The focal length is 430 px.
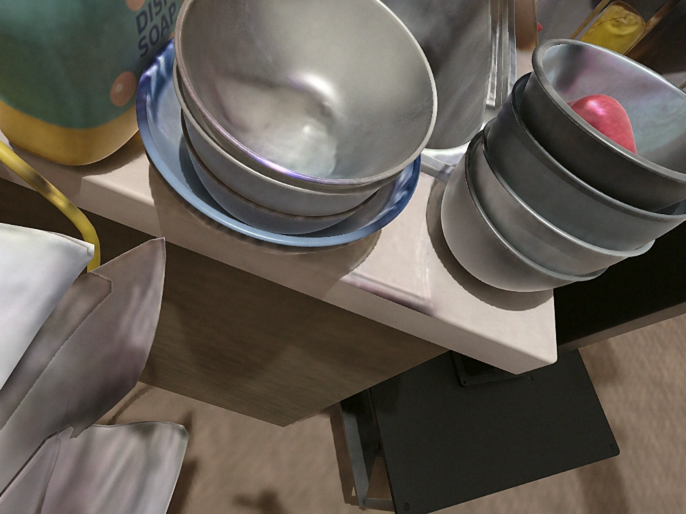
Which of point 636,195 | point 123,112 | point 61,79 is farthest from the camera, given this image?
point 123,112

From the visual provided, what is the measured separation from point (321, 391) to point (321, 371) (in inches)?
4.25

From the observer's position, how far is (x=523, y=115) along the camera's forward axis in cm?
27.6

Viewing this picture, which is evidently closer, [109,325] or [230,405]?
[109,325]

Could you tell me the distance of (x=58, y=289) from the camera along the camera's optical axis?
5.20 inches

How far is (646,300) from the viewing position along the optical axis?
22.11 inches

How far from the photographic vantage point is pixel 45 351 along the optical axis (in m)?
0.142

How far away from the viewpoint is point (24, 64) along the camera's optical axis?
209mm

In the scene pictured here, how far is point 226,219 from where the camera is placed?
9.17 inches

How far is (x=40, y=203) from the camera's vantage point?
15.04 inches

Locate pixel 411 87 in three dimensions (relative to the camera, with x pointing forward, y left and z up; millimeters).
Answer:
(266, -42, 104)

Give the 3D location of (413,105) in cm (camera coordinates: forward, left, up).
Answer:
(26.3, -4.3, 9.2)

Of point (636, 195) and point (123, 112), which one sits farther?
point (123, 112)

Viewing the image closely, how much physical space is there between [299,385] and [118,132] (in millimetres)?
508

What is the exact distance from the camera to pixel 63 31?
0.640ft

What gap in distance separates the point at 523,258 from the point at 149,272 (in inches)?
9.28

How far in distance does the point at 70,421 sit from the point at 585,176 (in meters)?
0.271
